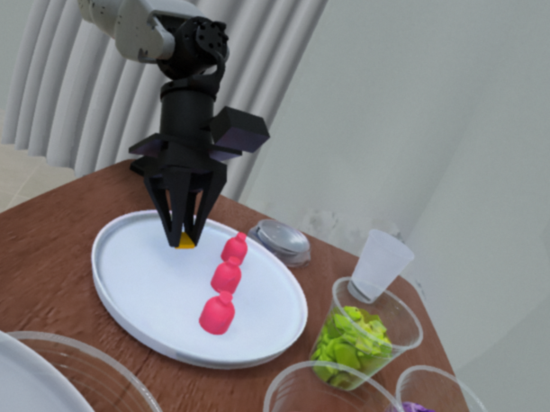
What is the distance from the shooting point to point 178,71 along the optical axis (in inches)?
13.48

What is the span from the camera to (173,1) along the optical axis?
36.6 centimetres

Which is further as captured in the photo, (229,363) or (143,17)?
(143,17)

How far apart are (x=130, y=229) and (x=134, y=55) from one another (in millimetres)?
210

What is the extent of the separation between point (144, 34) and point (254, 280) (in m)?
0.315

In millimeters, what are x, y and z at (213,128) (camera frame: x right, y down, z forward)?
(-50, -63, 264)

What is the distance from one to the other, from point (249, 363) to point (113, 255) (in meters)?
0.171

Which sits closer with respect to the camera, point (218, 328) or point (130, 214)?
point (218, 328)

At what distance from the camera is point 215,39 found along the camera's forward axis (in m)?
0.322

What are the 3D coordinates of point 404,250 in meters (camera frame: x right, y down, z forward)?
(0.195, 0.067, 0.473)

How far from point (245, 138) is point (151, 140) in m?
0.087

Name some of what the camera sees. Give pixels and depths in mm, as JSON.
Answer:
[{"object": "small pink bottle", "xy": [218, 316], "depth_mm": 267}, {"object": "white container", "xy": [379, 265], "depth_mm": 435}]

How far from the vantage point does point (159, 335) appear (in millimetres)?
247

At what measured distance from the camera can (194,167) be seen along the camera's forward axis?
12.01 inches

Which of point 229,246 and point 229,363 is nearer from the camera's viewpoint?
point 229,363

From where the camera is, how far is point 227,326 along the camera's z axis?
0.904 feet

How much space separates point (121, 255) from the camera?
313 millimetres

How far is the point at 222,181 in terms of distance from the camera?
0.330m
